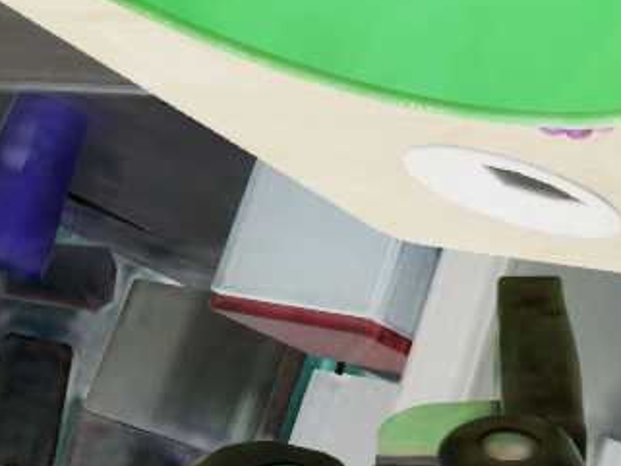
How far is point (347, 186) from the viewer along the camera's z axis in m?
0.69

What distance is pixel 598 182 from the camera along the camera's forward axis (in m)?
0.55

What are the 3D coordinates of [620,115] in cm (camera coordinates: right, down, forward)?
(5.6, -2.1, 26.4)

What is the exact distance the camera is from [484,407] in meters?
0.14

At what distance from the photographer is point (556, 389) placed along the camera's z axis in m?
0.14

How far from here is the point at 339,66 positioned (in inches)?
11.93

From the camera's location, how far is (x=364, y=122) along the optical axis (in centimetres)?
58.2

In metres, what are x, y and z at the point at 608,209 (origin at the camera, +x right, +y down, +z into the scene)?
(0.117, -0.009, 0.574)

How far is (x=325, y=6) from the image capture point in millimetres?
303

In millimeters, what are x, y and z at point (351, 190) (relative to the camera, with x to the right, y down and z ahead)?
(19, -20, 698)

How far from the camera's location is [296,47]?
0.30 meters

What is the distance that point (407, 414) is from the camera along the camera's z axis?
0.14 m
